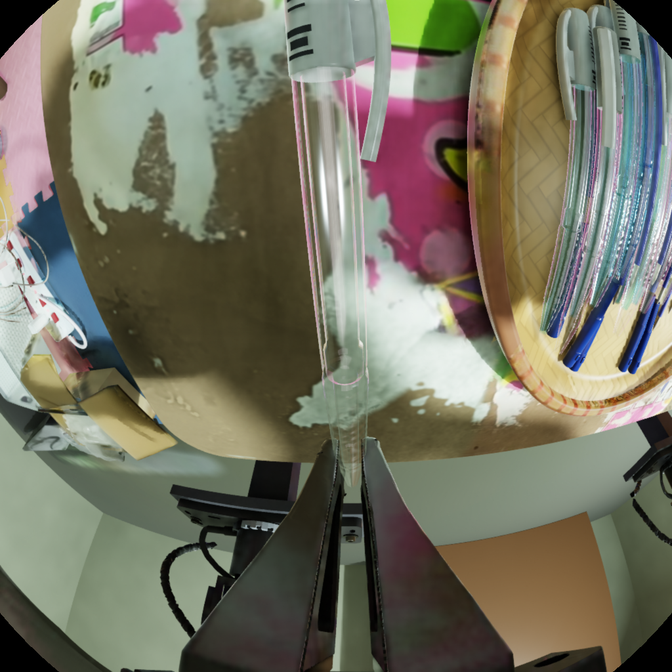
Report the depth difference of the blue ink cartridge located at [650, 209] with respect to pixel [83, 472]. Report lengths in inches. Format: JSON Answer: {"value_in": -42.2}
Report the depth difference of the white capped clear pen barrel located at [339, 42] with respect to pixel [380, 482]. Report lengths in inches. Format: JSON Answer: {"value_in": -1.6}
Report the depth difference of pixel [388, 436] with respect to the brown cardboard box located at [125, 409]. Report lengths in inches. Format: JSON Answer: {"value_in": -9.7}
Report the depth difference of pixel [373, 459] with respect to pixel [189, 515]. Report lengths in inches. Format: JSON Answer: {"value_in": -7.5}
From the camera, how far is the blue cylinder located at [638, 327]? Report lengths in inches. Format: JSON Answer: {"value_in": 4.4}
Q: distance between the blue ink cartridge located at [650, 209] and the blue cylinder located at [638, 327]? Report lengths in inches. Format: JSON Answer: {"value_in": 3.4}
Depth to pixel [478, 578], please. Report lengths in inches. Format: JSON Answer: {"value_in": 45.0}
